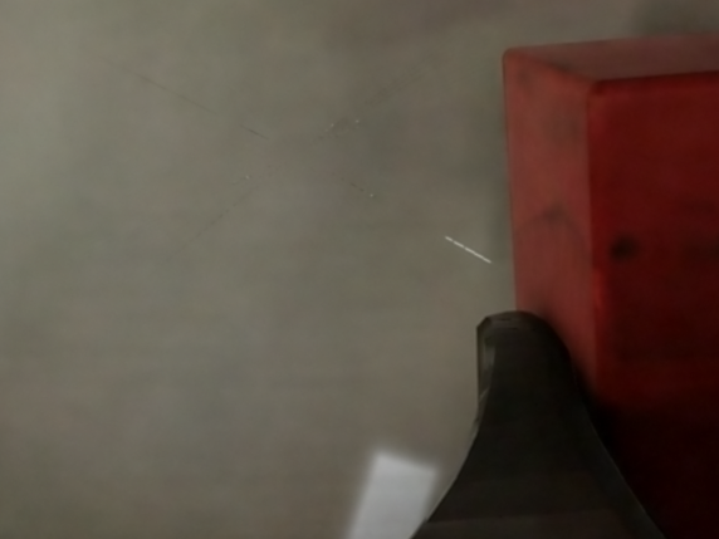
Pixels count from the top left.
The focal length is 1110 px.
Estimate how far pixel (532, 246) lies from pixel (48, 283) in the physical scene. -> 82 mm
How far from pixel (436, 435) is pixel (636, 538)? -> 110 mm
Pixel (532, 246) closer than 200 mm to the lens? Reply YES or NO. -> YES
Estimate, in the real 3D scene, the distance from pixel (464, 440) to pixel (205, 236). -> 53 mm
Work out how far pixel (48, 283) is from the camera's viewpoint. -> 173 mm
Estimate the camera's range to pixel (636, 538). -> 70 mm
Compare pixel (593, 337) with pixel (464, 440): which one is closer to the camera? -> Pixel (593, 337)
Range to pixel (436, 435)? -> 179 mm
